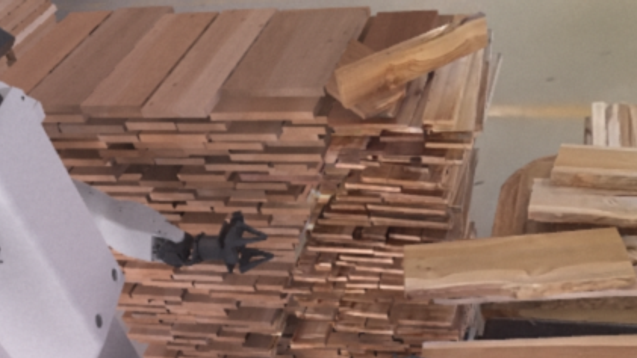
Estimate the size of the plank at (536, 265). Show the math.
Real span ~ 47.3 cm
Edges: (404, 277), (629, 258)
Span in the image = sqrt((629 - 404)**2 + (277 - 258)**2) = 226 px
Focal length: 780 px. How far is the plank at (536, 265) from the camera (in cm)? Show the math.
Depth = focal length * real span / span in the image = 780 * 47.3 / 226 = 163.2 cm
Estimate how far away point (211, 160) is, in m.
1.866
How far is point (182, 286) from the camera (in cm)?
226.3
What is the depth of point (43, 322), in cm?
132.4
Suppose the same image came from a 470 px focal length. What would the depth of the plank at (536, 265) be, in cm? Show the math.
Depth = focal length * real span / span in the image = 470 * 47.3 / 226 = 98.4 cm
